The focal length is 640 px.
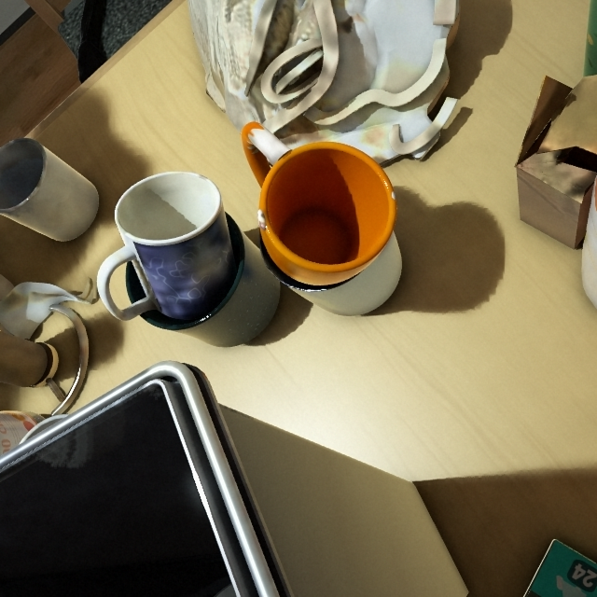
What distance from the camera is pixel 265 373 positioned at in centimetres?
54.2

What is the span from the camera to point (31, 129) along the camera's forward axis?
6.142 ft

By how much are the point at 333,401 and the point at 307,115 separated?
23.6 cm

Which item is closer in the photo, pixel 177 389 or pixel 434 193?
pixel 177 389

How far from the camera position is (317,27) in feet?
1.623

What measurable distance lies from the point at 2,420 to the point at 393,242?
358mm

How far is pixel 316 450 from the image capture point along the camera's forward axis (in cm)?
25.9

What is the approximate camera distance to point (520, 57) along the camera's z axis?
0.542m

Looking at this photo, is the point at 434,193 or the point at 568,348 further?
the point at 434,193

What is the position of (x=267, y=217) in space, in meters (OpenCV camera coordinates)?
(-0.019, -0.049, 0.387)

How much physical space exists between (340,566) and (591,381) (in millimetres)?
314

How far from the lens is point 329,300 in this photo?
0.471 meters

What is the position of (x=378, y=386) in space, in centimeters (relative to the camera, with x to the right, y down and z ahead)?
(6.3, 7.0, 50.5)

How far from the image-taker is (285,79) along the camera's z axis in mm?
500

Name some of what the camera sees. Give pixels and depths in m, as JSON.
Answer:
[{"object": "orange mug", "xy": [344, 228], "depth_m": 0.475}, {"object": "kitchen roll holder", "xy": [84, 345], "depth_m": 0.606}]

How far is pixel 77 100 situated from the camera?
0.715m

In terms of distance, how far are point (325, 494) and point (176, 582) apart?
0.162 m
